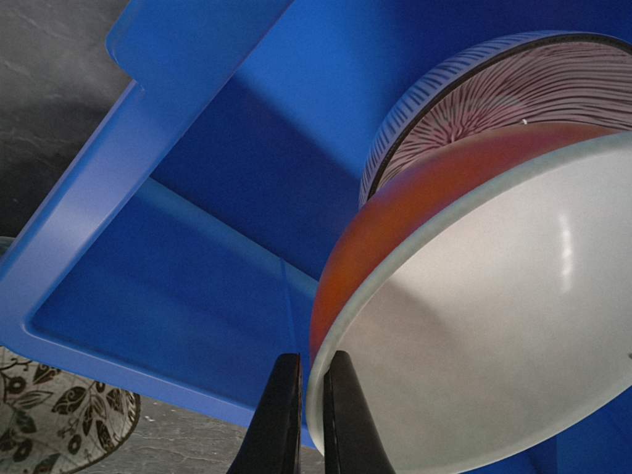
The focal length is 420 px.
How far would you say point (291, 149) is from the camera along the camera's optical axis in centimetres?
18.6

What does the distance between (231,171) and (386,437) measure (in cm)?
12.2

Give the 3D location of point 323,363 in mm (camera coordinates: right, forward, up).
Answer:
(2, 86, -26)

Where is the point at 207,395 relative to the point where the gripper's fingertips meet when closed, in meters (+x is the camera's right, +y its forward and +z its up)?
(-0.033, 0.029, -0.016)

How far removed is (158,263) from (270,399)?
0.086 meters

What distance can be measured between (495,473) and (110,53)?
11.12 inches

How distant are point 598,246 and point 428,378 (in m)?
0.072

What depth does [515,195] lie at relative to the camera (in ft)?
0.433

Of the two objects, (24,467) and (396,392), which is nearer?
(396,392)

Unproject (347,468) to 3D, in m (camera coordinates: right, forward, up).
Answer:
(0.005, 0.065, -0.036)

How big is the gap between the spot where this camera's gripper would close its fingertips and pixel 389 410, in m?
0.054

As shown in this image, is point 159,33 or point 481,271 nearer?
point 159,33

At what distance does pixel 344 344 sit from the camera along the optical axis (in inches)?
5.33

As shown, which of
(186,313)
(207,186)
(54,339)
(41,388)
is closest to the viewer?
(54,339)

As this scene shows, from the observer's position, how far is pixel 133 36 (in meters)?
0.070

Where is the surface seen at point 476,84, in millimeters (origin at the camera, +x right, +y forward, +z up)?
(63, 166, 60)

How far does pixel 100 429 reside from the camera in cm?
19.4

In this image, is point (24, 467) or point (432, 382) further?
point (24, 467)

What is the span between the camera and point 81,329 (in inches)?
4.45

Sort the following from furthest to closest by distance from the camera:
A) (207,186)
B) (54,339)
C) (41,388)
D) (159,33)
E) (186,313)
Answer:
(41,388) → (207,186) → (186,313) → (54,339) → (159,33)

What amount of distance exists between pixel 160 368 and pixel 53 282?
0.041m

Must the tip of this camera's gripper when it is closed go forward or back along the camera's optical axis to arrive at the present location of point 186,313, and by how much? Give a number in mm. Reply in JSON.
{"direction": "forward", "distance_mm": 43}

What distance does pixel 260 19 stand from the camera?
0.073m

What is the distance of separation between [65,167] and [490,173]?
0.177 meters

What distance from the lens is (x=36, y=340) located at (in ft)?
0.346

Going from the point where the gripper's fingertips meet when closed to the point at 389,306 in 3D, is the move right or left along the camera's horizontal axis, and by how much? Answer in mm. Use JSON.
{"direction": "right", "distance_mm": 26}

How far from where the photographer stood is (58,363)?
0.365ft
